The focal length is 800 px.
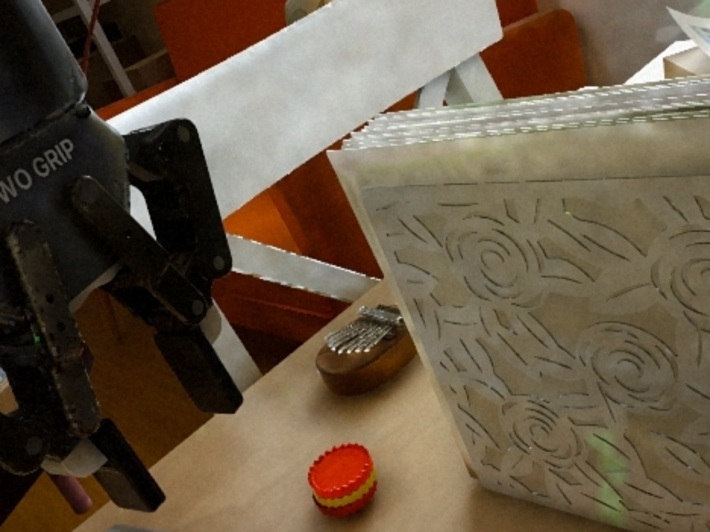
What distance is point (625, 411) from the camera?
0.269 m

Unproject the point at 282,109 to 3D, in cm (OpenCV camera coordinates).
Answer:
(-5.5, -11.8, 60.7)

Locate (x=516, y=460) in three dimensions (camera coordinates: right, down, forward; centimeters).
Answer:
(6.6, 7.9, 32.5)

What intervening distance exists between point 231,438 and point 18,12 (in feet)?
0.990

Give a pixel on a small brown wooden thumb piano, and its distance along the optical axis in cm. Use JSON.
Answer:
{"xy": [364, 364], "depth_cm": 44.6}

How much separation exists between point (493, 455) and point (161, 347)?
14.4 cm

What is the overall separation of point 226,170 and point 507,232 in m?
0.348

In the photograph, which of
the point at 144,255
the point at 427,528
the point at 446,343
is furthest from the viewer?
the point at 427,528

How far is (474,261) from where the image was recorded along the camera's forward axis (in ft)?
0.895

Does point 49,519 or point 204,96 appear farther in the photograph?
point 49,519

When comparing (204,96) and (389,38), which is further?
(389,38)

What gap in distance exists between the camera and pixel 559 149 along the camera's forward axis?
227 millimetres

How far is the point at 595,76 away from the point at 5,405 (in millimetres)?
1350

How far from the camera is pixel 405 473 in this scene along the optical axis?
0.381 metres

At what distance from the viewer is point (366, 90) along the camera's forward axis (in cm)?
64.5

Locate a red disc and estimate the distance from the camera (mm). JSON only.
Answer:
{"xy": [346, 461], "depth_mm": 381}

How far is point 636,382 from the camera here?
0.258 m

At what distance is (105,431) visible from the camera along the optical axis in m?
0.252

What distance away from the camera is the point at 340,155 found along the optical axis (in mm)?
287
